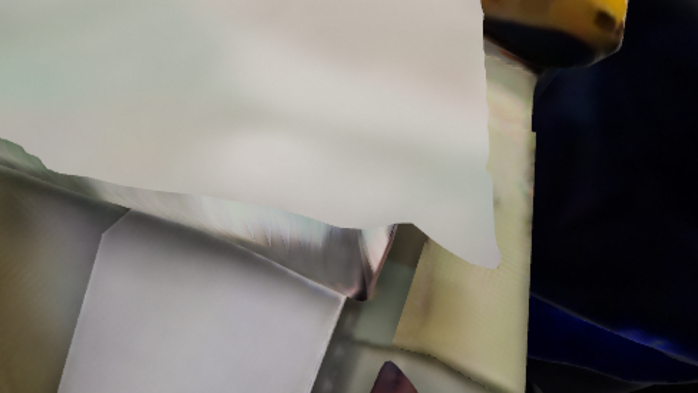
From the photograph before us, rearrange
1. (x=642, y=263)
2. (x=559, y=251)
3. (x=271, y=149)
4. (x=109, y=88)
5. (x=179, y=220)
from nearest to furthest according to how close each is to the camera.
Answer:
(x=271, y=149)
(x=109, y=88)
(x=179, y=220)
(x=642, y=263)
(x=559, y=251)

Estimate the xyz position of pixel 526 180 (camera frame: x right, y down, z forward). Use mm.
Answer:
(93, -9, 232)

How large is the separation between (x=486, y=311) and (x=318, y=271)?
2.94 inches

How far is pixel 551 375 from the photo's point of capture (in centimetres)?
67.1

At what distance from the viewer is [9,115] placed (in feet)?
0.629

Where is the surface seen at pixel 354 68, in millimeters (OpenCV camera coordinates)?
(3, -55, 196)

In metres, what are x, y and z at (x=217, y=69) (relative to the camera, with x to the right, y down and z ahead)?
(-0.055, -0.054, 0.200)

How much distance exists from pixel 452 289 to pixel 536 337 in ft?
0.670

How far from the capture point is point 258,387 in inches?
7.09

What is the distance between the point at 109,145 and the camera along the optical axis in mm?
180

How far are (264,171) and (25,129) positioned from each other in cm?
9.6

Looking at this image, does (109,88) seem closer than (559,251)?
Yes

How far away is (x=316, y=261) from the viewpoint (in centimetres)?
18.5

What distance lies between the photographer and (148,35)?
8.48 inches

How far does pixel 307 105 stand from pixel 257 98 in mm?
21

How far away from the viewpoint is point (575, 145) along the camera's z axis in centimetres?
29.3

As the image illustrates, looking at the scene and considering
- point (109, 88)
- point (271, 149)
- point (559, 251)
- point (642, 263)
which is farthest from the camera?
point (559, 251)

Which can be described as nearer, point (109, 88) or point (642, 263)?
point (109, 88)

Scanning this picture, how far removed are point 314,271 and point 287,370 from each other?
3.9cm

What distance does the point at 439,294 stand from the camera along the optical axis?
202mm

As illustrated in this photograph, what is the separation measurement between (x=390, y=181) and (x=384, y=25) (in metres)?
0.089

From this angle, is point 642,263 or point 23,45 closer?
point 23,45

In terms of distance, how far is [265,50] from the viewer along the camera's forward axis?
0.205 metres
